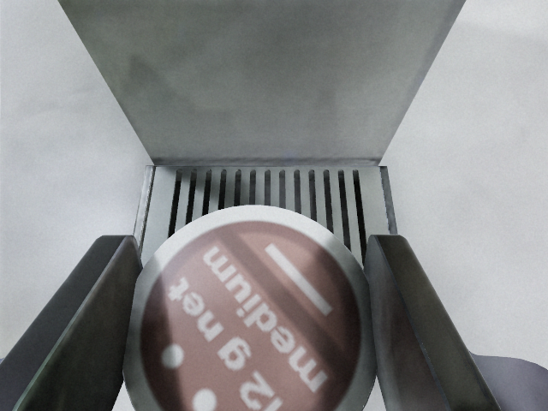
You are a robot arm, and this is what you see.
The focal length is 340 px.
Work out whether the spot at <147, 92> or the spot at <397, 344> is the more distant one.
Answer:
spot at <147, 92>
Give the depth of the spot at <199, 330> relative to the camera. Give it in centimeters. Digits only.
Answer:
6.5
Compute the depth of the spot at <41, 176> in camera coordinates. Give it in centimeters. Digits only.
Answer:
18.3
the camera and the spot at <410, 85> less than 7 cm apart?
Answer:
no
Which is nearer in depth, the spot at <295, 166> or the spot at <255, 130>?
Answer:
spot at <255, 130>
